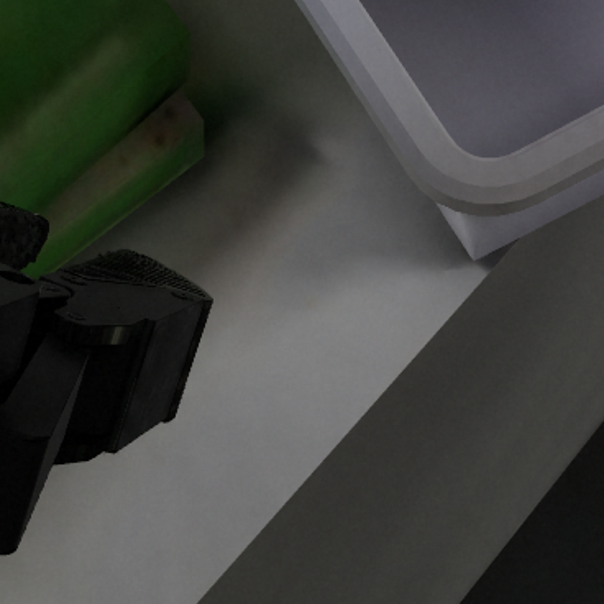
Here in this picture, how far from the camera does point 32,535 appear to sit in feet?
1.122

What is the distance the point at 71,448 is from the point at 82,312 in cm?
2.4

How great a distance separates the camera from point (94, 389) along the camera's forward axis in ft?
0.779

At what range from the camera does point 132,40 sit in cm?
37.2

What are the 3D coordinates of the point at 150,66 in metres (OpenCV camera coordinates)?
(-0.042, -0.064, 0.368)

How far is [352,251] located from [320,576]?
5.38 inches

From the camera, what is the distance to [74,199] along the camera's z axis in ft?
1.219

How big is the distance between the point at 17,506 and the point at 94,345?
2.40 inches

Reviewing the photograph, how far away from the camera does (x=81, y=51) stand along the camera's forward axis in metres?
0.369

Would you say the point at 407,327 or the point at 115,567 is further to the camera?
the point at 407,327

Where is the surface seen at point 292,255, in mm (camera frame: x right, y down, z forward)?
(-3, -13, 388)

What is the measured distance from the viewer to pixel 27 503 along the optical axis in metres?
0.179

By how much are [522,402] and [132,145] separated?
1.025 feet

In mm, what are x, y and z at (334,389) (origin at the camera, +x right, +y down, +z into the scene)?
(9, 25, 368)

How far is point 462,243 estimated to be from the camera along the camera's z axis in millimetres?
393

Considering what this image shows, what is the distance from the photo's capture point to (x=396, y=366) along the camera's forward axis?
1.222 ft

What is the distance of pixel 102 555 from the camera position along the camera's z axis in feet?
1.117

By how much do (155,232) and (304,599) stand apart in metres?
0.156

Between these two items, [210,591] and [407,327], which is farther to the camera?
[407,327]

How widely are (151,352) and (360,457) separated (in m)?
0.163
